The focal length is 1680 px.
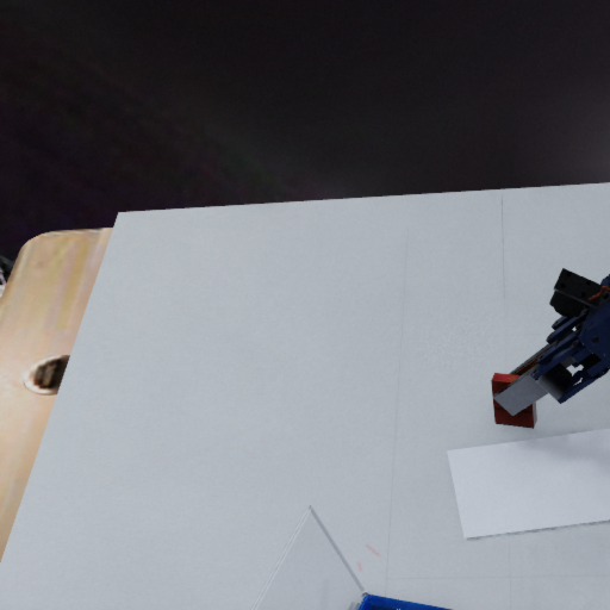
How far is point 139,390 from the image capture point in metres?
1.47

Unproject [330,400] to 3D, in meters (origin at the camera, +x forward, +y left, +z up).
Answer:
(1.422, -0.022, -0.081)

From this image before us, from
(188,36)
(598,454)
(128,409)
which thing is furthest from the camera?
(188,36)

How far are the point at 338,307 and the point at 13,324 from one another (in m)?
0.32

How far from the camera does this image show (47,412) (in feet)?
4.88

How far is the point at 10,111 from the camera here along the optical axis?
260.6 cm

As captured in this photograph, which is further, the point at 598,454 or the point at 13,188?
the point at 13,188

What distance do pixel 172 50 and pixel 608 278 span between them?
56.62 inches

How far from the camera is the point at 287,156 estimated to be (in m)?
2.69

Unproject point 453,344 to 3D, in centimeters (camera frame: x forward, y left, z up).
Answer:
(146.7, -13.0, -3.5)

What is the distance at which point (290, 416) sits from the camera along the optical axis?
1.41 metres

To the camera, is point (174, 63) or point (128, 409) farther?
point (174, 63)

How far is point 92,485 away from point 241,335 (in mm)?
224

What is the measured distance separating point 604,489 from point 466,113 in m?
1.41

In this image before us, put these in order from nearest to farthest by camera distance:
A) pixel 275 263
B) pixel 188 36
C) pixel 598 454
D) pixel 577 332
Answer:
pixel 577 332, pixel 598 454, pixel 275 263, pixel 188 36

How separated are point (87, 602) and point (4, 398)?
0.31 m

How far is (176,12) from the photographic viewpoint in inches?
100.32

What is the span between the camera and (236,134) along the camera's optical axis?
2.66 metres

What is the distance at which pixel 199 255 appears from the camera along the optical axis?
1639 millimetres

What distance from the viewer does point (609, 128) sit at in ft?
8.59

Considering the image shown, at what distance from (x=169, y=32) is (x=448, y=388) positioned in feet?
4.24

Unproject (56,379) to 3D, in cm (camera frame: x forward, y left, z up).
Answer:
(152.6, 22.6, -6.8)

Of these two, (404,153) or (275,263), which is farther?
(404,153)
